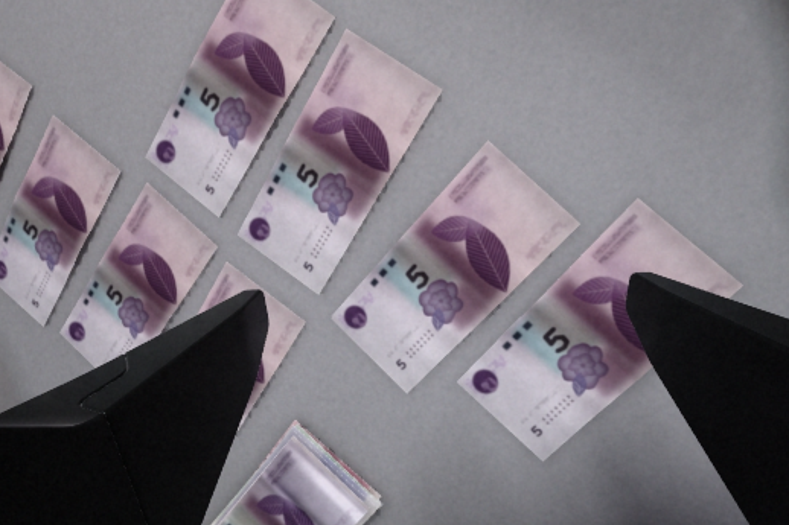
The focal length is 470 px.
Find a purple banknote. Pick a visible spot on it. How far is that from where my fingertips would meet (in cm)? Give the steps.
Where the fingertips would meet: at (447, 301), depth ≈ 11.3 cm
Purple banknote: at (536, 361), depth ≈ 24.9 cm
Ahead = object depth - fingertip depth = 24.9 - 11.3 = 13.6 cm
Right of the fingertips ≈ 5.7 cm
Down from the fingertips ≈ 5.1 cm
Straight-line distance = sqrt(ahead^2 + right^2 + down^2) = sqrt(13.6^2 + 5.7^2 + 5.1^2) = 15.6 cm
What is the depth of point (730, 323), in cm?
8.0
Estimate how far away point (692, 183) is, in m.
0.221
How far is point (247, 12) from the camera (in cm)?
26.4
